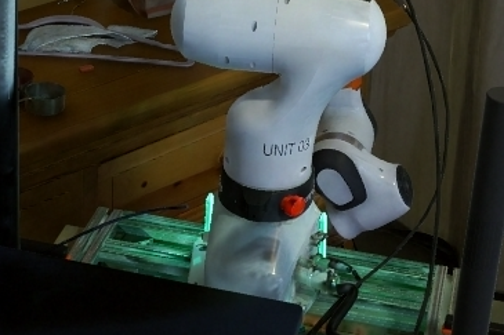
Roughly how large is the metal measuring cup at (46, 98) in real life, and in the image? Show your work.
Actual size: about 6.0 cm
Edges: (23, 98), (64, 98)
Size in the image = 64 - 23 = 41 px
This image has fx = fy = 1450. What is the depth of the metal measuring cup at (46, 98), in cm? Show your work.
Depth = focal length * actual size / size in the image = 1450 * 6.0 / 41 = 212.2 cm
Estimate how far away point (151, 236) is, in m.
1.97
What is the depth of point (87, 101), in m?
2.17
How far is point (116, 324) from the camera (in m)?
1.52
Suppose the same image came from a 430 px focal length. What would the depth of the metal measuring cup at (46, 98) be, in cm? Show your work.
Depth = focal length * actual size / size in the image = 430 * 6.0 / 41 = 62.9 cm
